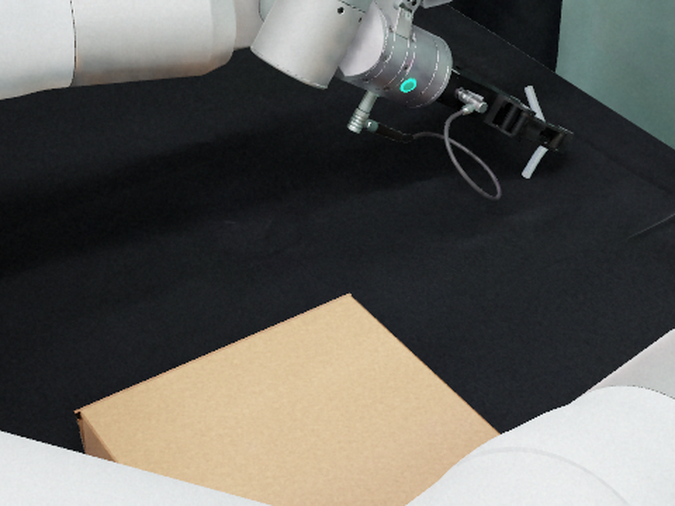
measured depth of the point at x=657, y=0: 150 centimeters
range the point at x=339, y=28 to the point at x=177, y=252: 23 centimeters
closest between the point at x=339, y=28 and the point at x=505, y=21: The point at x=339, y=28
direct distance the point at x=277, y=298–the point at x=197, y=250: 9 centimeters
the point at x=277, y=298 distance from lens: 97 centimeters
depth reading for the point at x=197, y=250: 102 centimeters
